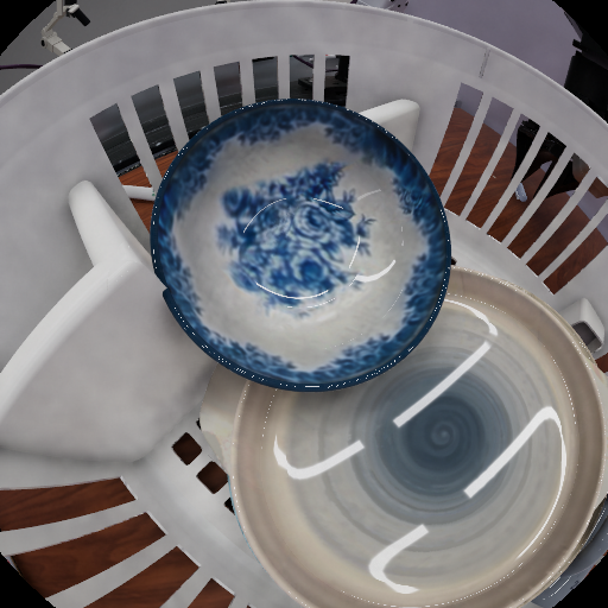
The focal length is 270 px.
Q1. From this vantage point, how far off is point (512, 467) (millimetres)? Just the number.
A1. 82

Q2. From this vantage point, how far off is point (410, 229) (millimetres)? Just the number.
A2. 120

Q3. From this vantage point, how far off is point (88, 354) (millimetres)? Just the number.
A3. 65

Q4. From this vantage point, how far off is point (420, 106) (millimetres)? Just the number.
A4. 132

